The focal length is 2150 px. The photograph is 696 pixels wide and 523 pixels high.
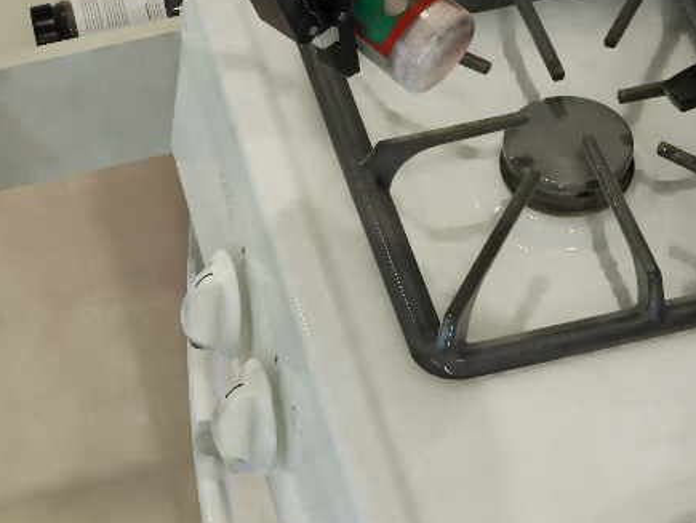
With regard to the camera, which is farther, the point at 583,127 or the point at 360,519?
the point at 583,127

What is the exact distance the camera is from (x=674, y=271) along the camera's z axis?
1103 mm

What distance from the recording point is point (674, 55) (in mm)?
1203

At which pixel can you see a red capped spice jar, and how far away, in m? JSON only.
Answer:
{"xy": [413, 23], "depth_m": 0.954}

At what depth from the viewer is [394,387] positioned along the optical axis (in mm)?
1022

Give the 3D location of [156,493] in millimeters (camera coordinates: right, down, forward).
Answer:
(-185, 224, 2072)

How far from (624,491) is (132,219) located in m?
1.37

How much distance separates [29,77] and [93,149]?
0.08 metres

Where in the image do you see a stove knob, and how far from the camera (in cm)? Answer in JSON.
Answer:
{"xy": [256, 427], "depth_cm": 108.1}

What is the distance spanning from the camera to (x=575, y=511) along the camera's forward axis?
3.203 ft

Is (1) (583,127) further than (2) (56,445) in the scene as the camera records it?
No

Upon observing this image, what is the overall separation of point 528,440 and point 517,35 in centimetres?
29.4

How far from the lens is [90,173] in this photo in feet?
7.67

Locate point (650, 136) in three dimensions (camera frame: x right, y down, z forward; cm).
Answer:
(16.3, -6.7, 116.3)

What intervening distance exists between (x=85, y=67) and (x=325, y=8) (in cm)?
37.6

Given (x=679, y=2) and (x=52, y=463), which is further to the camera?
(x=52, y=463)

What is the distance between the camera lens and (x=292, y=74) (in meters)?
1.16

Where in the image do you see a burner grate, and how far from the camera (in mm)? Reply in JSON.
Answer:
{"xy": [442, 357], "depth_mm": 1019}

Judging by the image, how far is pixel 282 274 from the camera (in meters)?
1.06

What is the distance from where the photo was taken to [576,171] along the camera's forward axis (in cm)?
110.5
